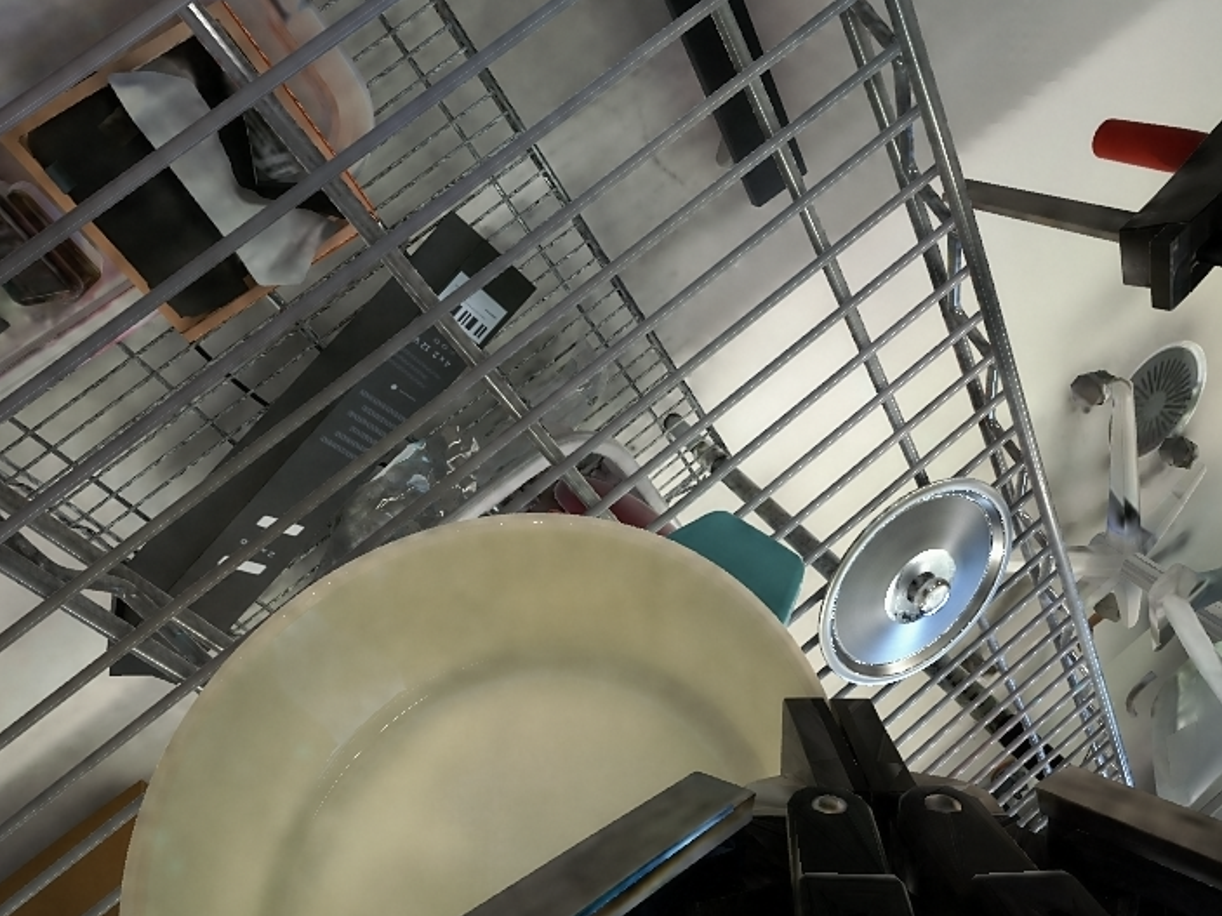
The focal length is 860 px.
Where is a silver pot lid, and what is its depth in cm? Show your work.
Position in the image: (883, 626)
Edge pixels: (829, 667), (1001, 495)
Size in the image = √((1001 − 829)² + (667 − 495)²) = 243 px
Real size ≈ 9.8 cm
Distance = focal length × real size ÷ size in the image = 860 × 9.8 ÷ 243 = 34.7 cm
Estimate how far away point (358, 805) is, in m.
0.206
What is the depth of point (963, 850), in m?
0.108
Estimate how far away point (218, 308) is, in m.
0.509
